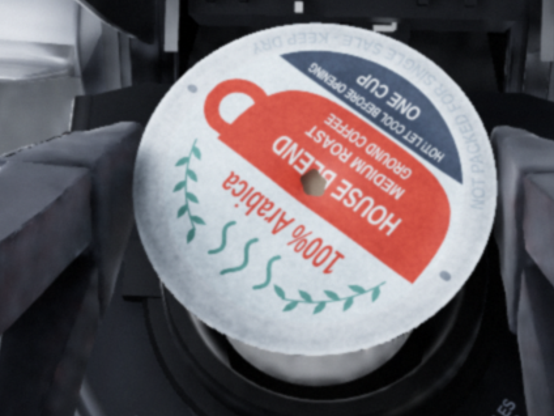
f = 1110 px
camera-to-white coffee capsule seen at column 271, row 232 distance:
15.1 centimetres
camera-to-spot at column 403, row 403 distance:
17.4 centimetres
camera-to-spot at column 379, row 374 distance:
22.1 centimetres
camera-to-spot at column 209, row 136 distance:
15.7 centimetres
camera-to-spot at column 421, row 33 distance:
32.1 centimetres
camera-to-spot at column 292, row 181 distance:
15.5 centimetres
